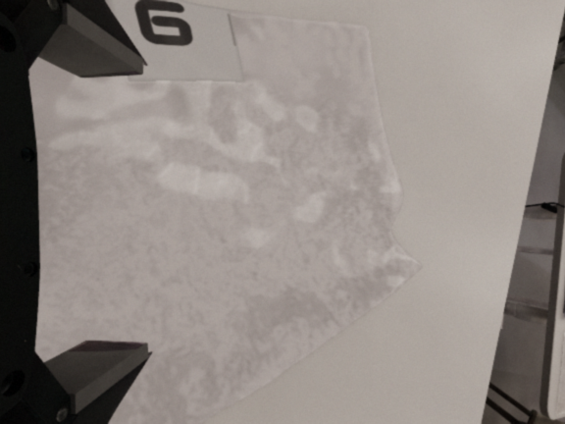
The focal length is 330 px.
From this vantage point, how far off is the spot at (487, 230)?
329 millimetres.

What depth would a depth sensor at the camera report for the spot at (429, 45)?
278 millimetres.

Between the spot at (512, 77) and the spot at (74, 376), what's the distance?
453 millimetres.

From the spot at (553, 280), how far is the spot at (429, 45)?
678 millimetres.

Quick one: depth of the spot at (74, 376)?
112 millimetres.

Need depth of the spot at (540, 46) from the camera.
386 millimetres.

